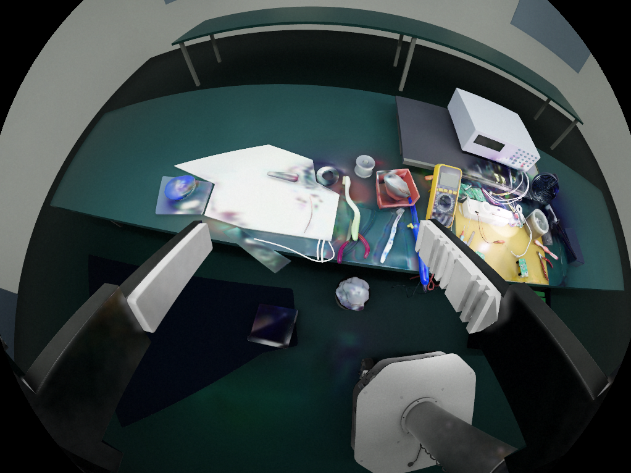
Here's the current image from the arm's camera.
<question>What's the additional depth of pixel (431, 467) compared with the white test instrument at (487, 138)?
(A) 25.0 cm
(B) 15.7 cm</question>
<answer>(A) 25.0 cm</answer>
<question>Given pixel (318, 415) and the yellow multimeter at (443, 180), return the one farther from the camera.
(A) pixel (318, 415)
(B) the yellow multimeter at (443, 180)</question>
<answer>(A) pixel (318, 415)</answer>
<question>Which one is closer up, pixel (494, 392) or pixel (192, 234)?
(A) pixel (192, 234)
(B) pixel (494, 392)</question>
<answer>(A) pixel (192, 234)</answer>
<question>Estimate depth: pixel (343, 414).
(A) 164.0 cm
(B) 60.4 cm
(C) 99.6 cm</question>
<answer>(C) 99.6 cm</answer>
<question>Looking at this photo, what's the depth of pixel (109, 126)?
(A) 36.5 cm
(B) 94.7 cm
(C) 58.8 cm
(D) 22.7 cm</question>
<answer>(B) 94.7 cm</answer>
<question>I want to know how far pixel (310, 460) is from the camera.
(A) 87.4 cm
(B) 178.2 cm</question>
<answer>(A) 87.4 cm</answer>
